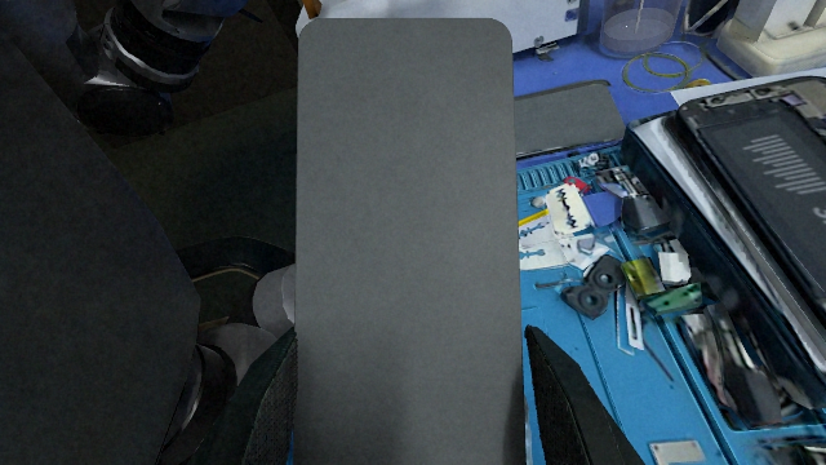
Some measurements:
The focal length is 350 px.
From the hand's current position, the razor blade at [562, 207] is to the right.
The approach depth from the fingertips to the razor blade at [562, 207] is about 13 centimetres.
